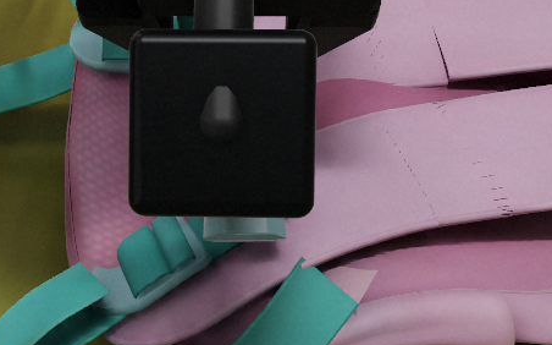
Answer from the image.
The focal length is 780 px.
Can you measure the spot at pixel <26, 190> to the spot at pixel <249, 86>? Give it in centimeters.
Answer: 20.4 centimeters.
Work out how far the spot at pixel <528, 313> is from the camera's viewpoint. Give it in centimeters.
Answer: 27.6 centimeters.
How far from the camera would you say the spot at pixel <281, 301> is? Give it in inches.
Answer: 10.0 inches.
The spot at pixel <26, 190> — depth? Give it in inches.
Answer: 13.6 inches.
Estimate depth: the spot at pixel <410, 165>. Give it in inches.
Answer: 11.3 inches.
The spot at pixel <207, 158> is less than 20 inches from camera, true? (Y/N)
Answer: Y.
